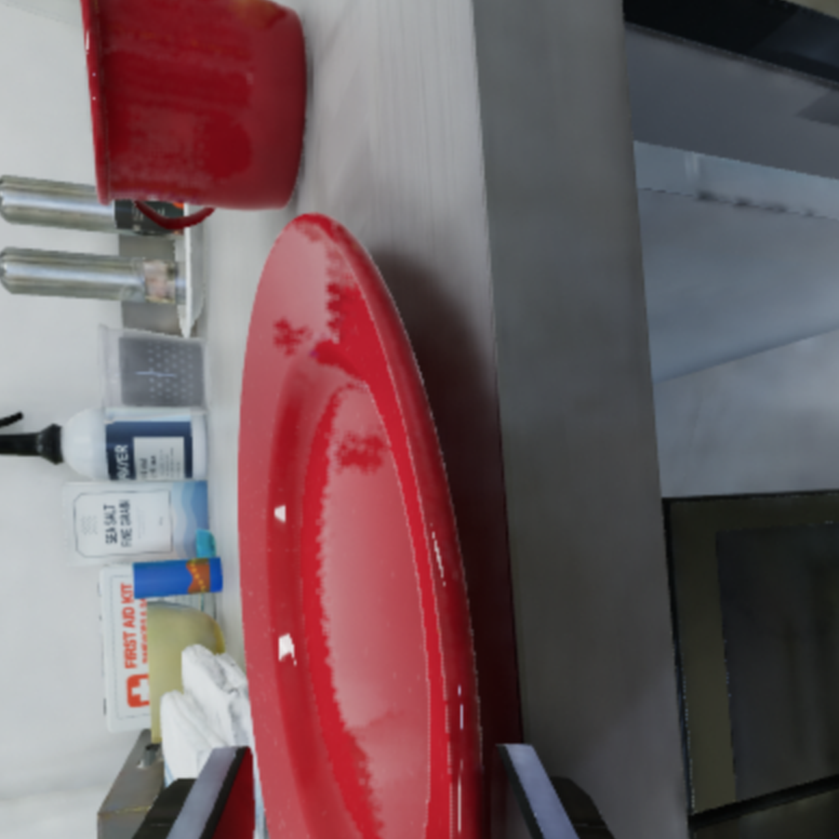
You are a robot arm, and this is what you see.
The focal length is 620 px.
The clear plastic container at pixel column 161, row 390 has a width of 113 mm.
The steel grinder at pixel column 152, row 280 has a depth from the camera of 739 mm.
